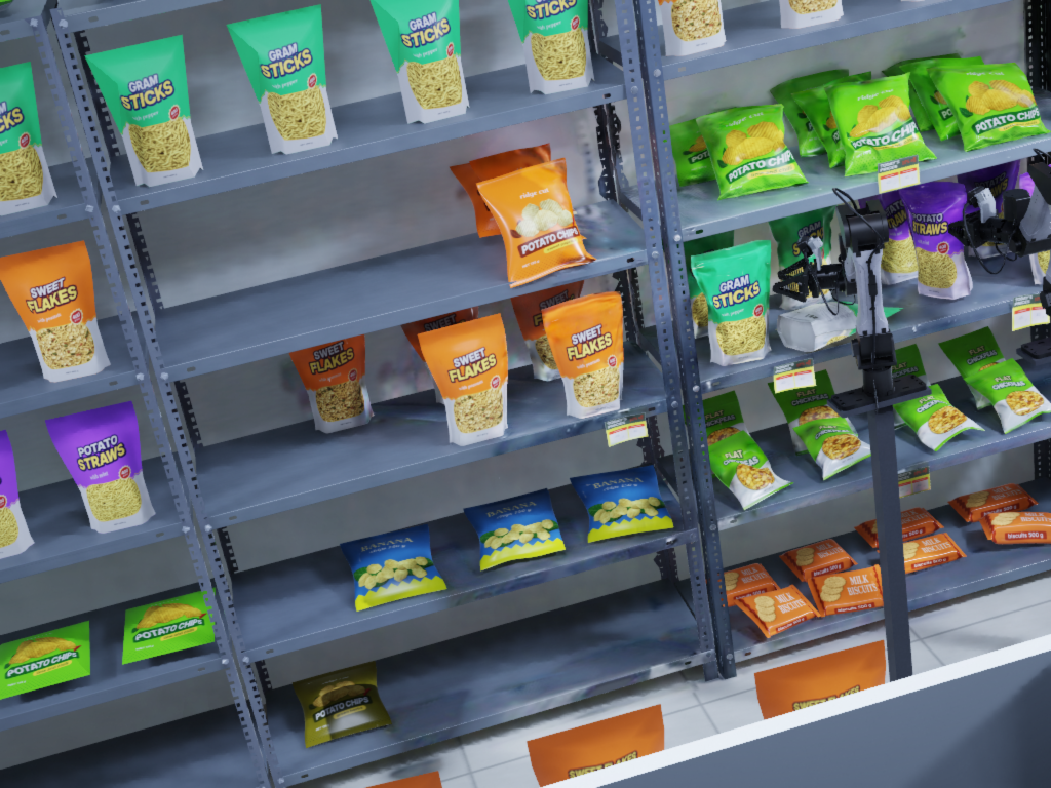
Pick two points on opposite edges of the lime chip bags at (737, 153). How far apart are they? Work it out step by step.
Real size ≈ 17.3 cm
Opposite edges: (711, 161), (783, 141)
Size in pixels = sqrt((783 - 711)^2 + (161 - 141)^2) = 75 px
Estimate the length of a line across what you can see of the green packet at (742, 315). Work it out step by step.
Real size ≈ 28.0 cm
Opposite edges: (729, 248), (752, 361)
Size in pixels = sqrt((752 - 729)^2 + (361 - 248)^2) = 115 px
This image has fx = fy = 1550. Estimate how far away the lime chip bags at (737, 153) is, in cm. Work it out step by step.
Distance = focal length * real size / size in pixels = 1550 * 17.3 / 75 = 357.5 cm
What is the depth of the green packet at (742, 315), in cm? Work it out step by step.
Distance = focal length * real size / size in pixels = 1550 * 28.0 / 115 = 377.4 cm
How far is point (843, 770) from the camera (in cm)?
187.8
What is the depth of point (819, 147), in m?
3.774
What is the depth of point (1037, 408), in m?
3.917
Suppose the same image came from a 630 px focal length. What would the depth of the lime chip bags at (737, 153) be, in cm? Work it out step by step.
Distance = focal length * real size / size in pixels = 630 * 17.3 / 75 = 145.3 cm
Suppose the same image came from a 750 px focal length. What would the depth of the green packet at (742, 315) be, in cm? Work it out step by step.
Distance = focal length * real size / size in pixels = 750 * 28.0 / 115 = 182.6 cm
